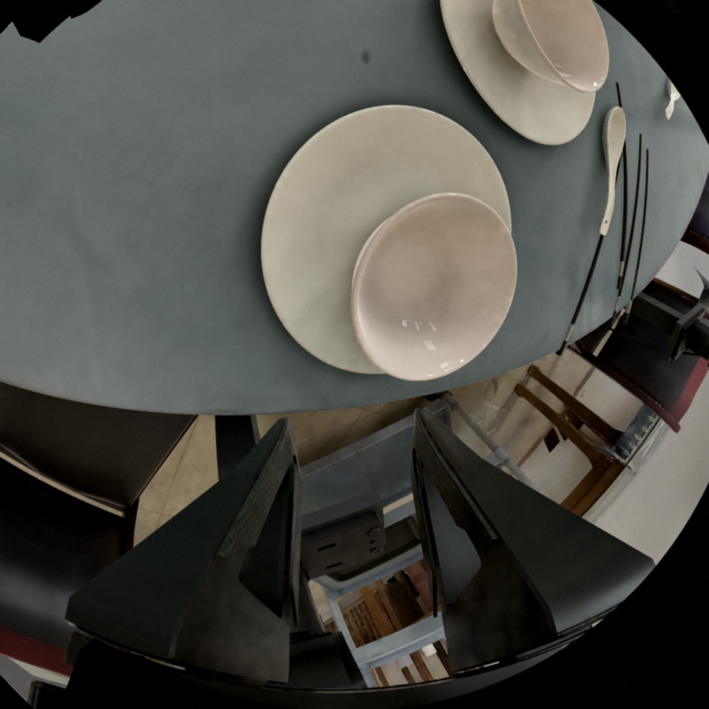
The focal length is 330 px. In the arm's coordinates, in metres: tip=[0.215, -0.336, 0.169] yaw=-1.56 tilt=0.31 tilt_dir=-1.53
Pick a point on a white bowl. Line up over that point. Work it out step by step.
White bowl: at (414, 291)
Spot straight below the gripper: (287, 306)
Gap right in the picture ≈ 0.088 m
Gap up in the picture ≈ -0.009 m (as if seen from straight overhead; perspective puts the point's pixel above the landing spot)
Picture right, in the arm's axes = (cos(yaw), sin(yaw)) = (cos(-1.56), sin(-1.56)) = (0.011, -1.000)
Picture up, in the arm's axes = (-sin(yaw), cos(yaw)) = (1.000, 0.011)
Move = gap right × picture right + gap up × picture up = 0.088 × (0.011, -1.000) + (-0.009) × (1.000, 0.011) = (-0.008, -0.088) m
New position = tip + move = (0.215, -0.336) + (-0.008, -0.088) = (0.207, -0.424) m
Distance to move = √((-0.008)² + (-0.088)²) = 0.088 m
Lined up before the move (within 0.02 m)? 0.088 ≥ 0.02, so no
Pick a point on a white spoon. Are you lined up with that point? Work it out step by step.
White spoon: at (615, 128)
Spot straight below the gripper: (287, 306)
Gap right in the picture ≈ 0.362 m
Gap up in the picture ≈ 0.153 m
Picture right, in the arm's axes = (cos(yaw), sin(yaw)) = (cos(-1.56), sin(-1.56)) = (0.011, -1.000)
Picture up, in the arm's axes = (-sin(yaw), cos(yaw)) = (1.000, 0.011)
Move = gap right × picture right + gap up × picture up = 0.362 × (0.011, -1.000) + 0.153 × (1.000, 0.011) = (0.157, -0.360) m
New position = tip + move = (0.215, -0.336) + (0.157, -0.360) = (0.372, -0.696) m
Distance to move = √(0.157² + (-0.360)²) = 0.393 m
Lined up (within 0.02 m)? 0.393 ≥ 0.02, so no
